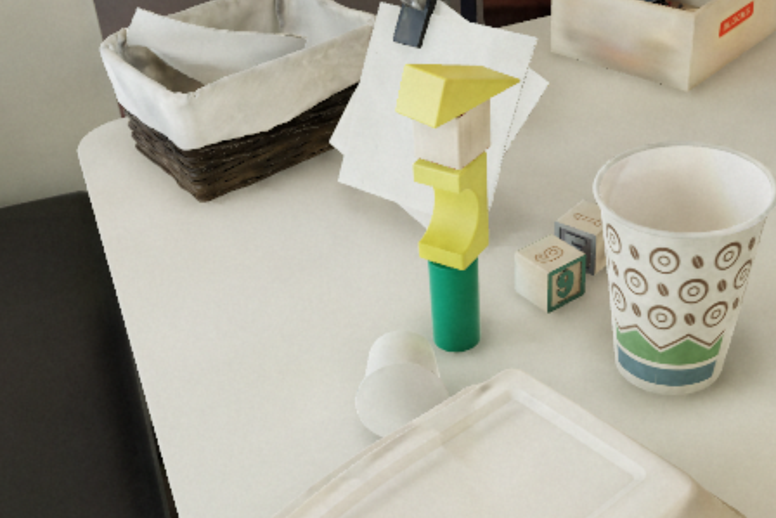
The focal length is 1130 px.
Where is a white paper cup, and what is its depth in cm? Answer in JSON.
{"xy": [669, 307], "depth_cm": 56.7}
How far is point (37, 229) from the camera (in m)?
1.319
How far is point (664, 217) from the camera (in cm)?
61.7
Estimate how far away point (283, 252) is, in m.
0.761
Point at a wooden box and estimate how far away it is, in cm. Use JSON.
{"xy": [648, 37], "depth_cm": 87.2}
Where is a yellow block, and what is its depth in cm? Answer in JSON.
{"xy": [465, 219], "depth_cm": 61.8}
